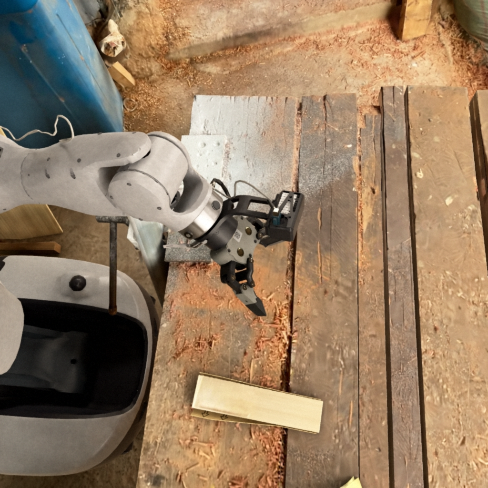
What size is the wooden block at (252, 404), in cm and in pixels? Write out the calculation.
Real size ≈ 21.4 cm
Edges: (194, 393), (320, 418)
Apparent size = √((320 − 194)² + (418 − 393)²) = 128 px
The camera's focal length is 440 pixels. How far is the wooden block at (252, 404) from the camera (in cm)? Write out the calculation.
Depth = focal length × real size / apparent size = 440 × 21.4 / 128 = 73.6 cm
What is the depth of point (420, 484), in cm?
68.7
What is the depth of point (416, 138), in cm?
89.9
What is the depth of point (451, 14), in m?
1.914
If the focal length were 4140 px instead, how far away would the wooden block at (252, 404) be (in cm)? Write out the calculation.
Depth = focal length × real size / apparent size = 4140 × 21.4 / 128 = 692.2 cm
